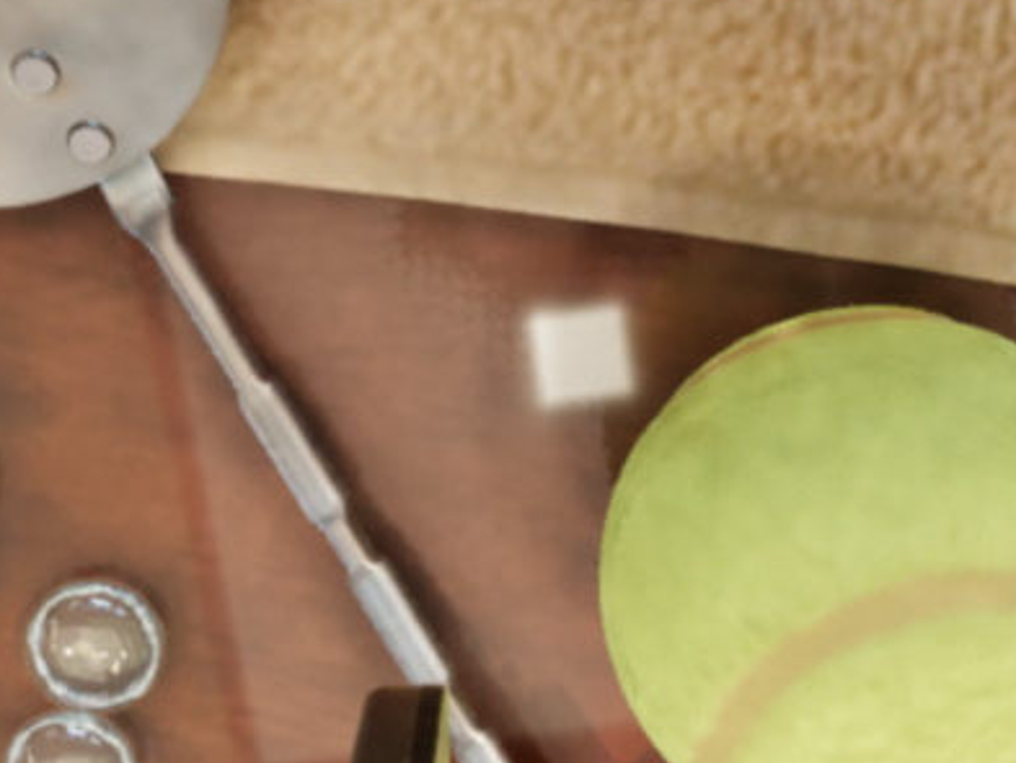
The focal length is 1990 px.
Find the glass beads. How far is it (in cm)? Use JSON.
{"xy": [81, 637], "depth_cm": 26.3}
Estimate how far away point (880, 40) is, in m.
0.239
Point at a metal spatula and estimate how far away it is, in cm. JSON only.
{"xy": [84, 42], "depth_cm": 23.8}
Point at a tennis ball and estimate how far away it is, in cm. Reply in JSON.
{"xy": [869, 629], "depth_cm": 20.2}
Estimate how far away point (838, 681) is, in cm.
20.3
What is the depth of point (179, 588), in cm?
27.1
